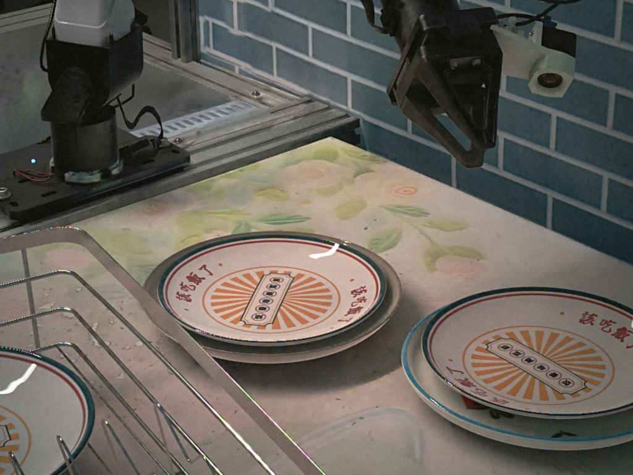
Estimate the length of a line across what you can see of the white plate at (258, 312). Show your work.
True size ≈ 18.1 cm
Edges: (157, 290), (385, 290)
Apparent size = 385 − 157 = 228 px
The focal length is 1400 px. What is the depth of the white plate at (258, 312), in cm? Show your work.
Depth = focal length × true size ÷ apparent size = 1400 × 18.1 ÷ 228 = 111.1 cm
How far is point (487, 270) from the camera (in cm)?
118.9
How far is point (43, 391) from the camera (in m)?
0.942
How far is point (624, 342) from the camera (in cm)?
104.4
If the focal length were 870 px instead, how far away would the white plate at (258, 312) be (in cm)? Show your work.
Depth = focal length × true size ÷ apparent size = 870 × 18.1 ÷ 228 = 69.1 cm
